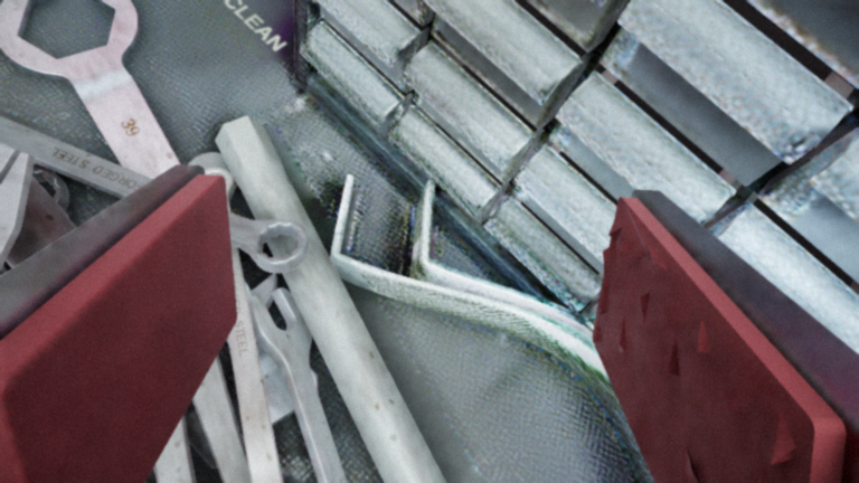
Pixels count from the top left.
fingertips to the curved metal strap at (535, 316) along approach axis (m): 0.136
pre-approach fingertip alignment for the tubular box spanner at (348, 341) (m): 0.030 left / 0.094 down
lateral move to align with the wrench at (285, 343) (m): 0.053 left
